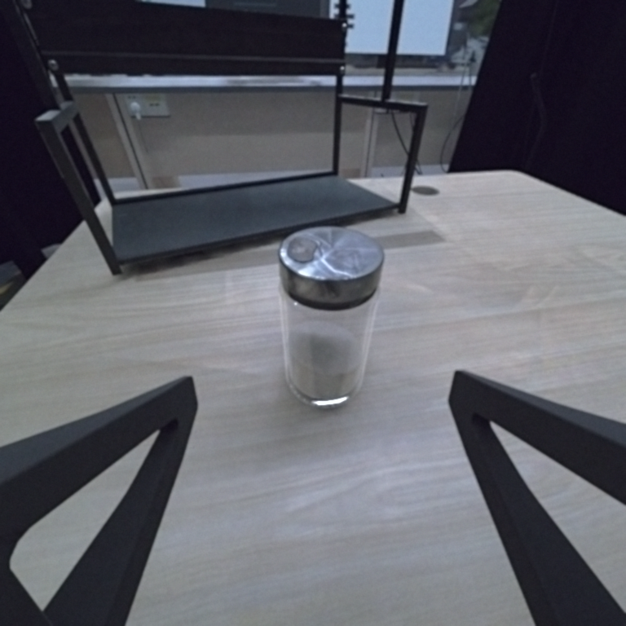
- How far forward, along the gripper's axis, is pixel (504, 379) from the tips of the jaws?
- 3.9 inches
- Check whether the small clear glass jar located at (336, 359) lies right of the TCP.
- yes
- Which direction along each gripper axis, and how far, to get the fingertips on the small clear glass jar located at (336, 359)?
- right: 0.4 inches, down: 1.0 inches and forward: 2.3 inches
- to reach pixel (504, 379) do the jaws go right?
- yes
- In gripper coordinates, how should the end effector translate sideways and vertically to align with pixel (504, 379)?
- right: 5.6 inches and down: 2.8 inches
